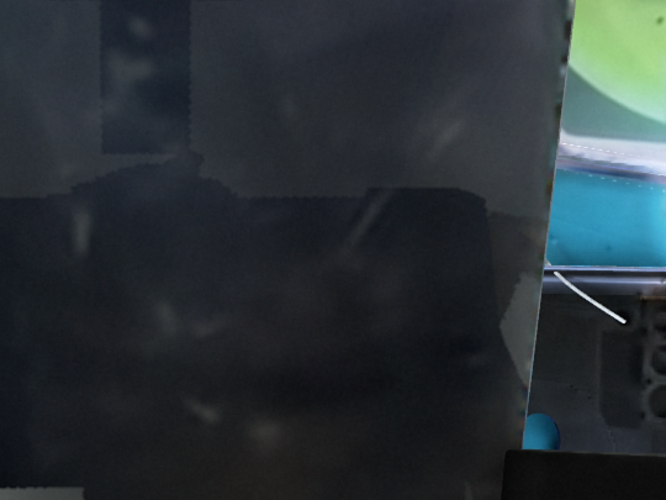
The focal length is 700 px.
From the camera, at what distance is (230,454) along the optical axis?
0.066 m

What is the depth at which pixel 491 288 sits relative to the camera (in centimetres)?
7.1

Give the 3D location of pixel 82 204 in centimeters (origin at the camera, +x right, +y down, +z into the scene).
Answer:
(-2.3, -0.4, 6.0)

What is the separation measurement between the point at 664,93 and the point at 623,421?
0.242 ft

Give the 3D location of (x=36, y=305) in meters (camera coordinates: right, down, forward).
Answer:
(-0.027, 0.005, 0.060)

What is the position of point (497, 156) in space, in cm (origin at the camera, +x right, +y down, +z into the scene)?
(1.4, -0.8, 6.9)

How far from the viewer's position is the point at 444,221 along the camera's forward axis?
0.225 feet

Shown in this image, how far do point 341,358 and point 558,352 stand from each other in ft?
0.376

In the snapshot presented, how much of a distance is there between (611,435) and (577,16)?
0.093 m

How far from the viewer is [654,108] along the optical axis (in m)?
0.181

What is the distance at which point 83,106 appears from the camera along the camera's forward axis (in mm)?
60

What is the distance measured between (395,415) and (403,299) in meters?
0.011

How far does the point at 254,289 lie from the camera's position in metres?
0.065

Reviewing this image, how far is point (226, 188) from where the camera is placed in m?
0.063

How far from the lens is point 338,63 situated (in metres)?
0.065

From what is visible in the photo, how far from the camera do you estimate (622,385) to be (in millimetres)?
174
